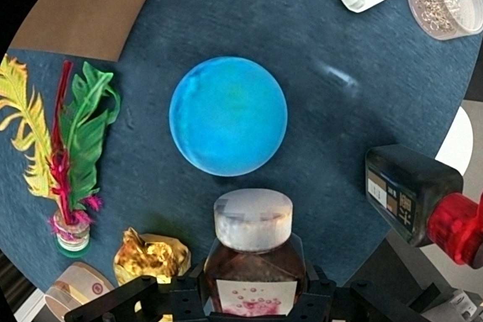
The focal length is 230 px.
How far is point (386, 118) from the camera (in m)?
0.153
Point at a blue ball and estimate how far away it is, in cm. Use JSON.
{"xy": [246, 106], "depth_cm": 9.3}
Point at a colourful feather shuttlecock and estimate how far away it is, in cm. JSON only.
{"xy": [65, 179], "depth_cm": 12.3}
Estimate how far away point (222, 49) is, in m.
0.141
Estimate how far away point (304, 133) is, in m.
0.156
